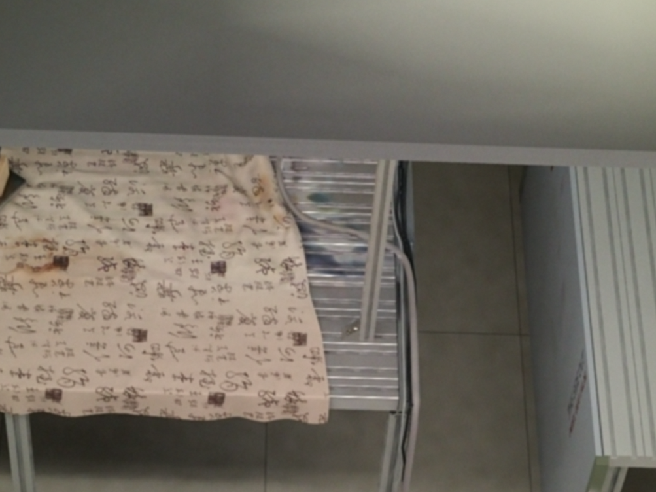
What's the distance to the surface at (424, 272) from the camera position? (Unit: cm) Return JSON. -> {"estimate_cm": 521}
What's the distance to the surface at (264, 307) from the camera position? (Unit: cm) Return JSON. -> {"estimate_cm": 419}
What's the distance to the surface at (358, 344) from the camera position? (Unit: cm) Return JSON. -> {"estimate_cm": 415}
